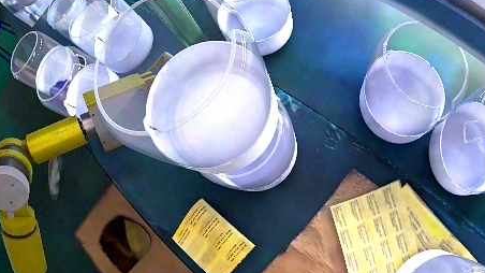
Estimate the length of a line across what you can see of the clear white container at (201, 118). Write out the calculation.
True span ~ 21.5 cm
Edge pixels: (98, 51), (277, 105)
Span in pixels = sqrt((277 - 98)**2 + (105 - 51)**2) = 187 px
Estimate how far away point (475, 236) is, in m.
0.330
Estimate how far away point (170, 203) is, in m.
0.618
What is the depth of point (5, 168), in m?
0.284
